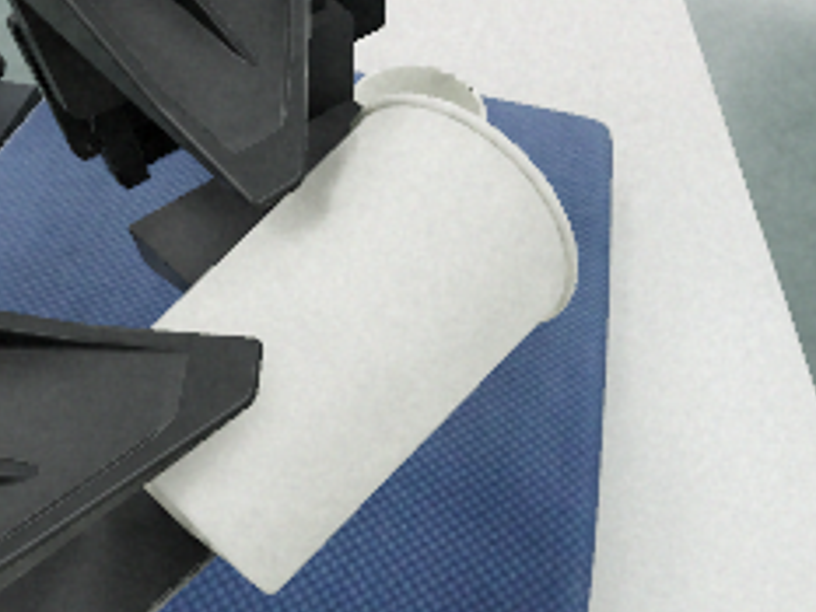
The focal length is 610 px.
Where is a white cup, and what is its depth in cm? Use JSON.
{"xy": [358, 326], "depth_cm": 11.7}
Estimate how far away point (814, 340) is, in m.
1.39
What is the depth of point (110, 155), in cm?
18.7
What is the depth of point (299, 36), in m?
0.14
